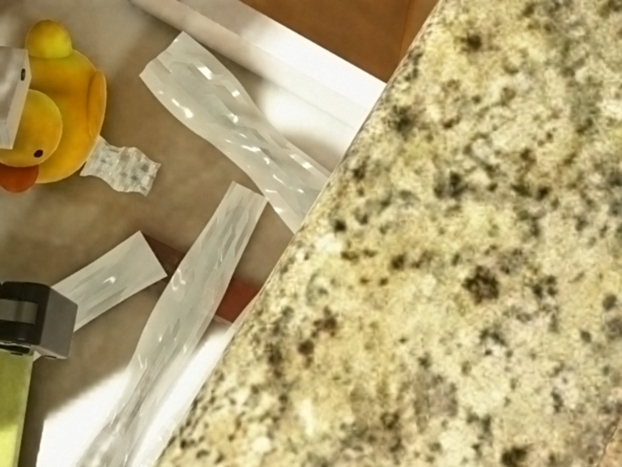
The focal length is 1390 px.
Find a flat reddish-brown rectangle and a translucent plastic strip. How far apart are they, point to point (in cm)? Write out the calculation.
Flat reddish-brown rectangle: at (240, 294), depth ≈ 73.4 cm
Translucent plastic strip: at (155, 374), depth ≈ 72.2 cm
Gap across the image ≈ 5.9 cm
Depth gap = 73.4 - 72.2 = 1.2 cm
Straight-line distance = √(gap across the image² + depth gap²) = √(5.9² + 1.2²) = 6.0 cm
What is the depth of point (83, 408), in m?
0.728
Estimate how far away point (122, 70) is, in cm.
76.2
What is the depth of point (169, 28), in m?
0.767
